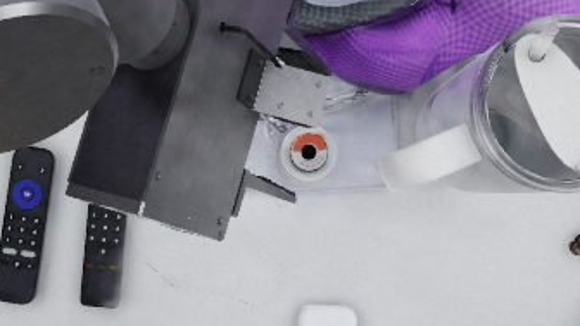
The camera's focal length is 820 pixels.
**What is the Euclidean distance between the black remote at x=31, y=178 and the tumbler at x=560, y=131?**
0.449m.

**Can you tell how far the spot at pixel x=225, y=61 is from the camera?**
0.388m.

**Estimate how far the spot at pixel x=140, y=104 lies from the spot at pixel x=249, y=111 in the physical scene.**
0.075m.

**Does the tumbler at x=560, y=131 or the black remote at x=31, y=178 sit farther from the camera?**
The black remote.

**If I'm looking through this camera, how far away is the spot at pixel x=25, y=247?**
0.709m.

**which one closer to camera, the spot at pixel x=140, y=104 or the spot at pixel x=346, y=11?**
The spot at pixel x=140, y=104.

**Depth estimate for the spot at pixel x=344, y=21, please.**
0.648m.

